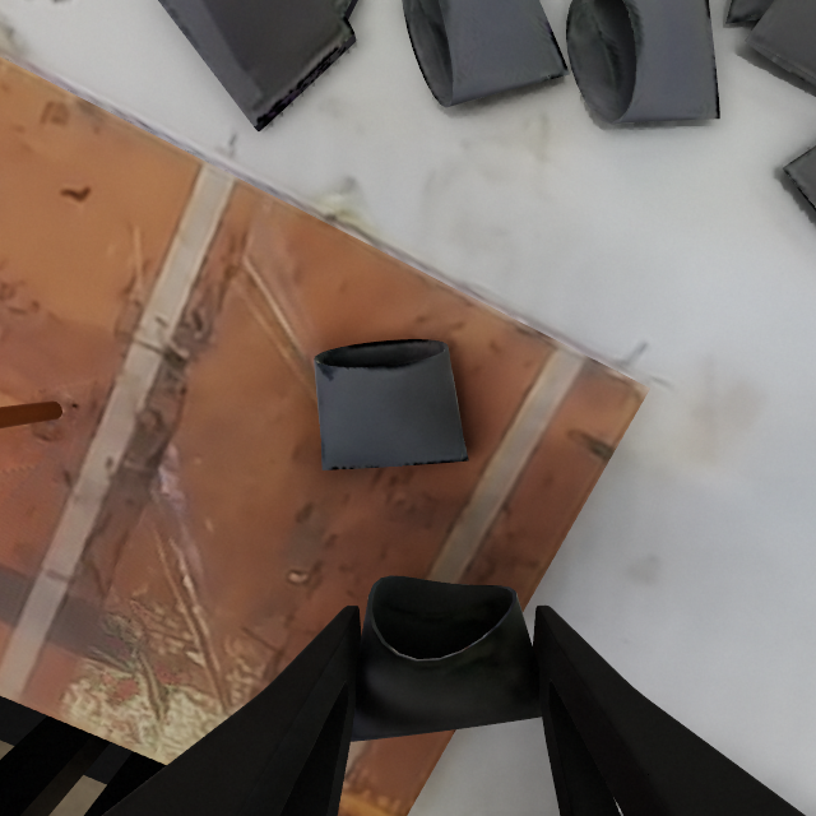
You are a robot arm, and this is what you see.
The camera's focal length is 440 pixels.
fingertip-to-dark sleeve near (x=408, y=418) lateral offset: 1 cm to the left
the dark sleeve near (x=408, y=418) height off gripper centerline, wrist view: 4 cm up
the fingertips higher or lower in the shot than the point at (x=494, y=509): lower
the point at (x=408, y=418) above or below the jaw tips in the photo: above
